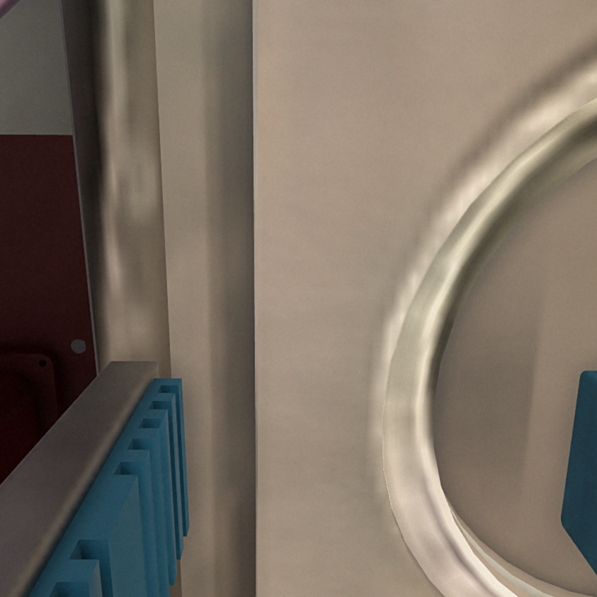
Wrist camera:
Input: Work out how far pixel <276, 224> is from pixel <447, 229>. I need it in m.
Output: About 0.020 m
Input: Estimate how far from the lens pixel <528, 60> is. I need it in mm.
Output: About 63 mm
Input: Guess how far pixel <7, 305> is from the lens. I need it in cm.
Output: About 46.2 cm
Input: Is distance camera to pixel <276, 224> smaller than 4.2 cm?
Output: No
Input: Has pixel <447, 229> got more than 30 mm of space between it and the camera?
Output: Yes
